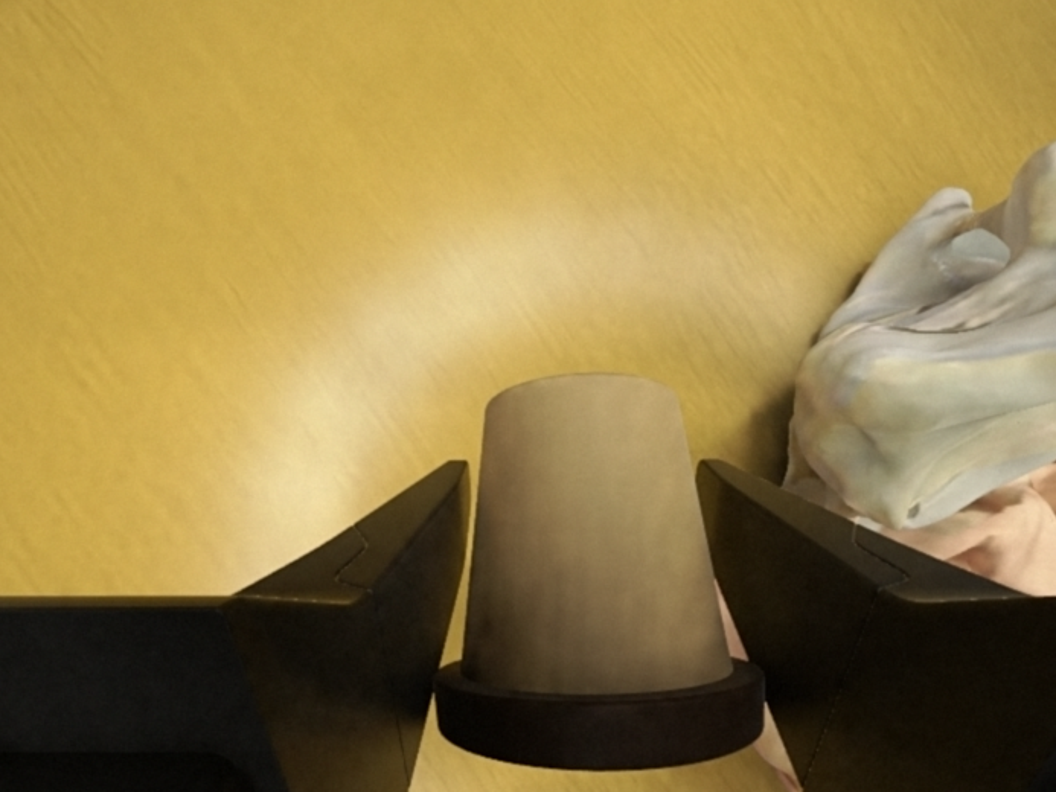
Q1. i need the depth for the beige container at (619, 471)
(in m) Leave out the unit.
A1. 0.078

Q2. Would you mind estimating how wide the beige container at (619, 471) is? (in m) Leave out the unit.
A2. 0.037

